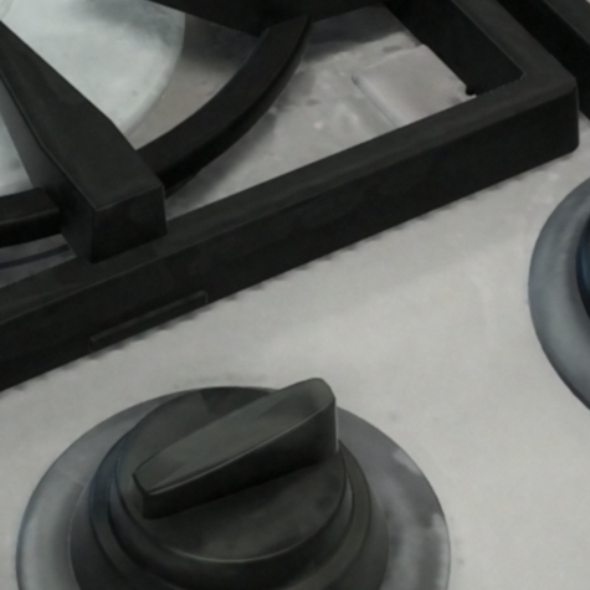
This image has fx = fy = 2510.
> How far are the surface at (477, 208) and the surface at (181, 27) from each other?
around 53 millimetres
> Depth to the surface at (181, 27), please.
around 358 millimetres
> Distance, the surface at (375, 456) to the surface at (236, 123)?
around 52 millimetres
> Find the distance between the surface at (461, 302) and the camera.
around 325 millimetres
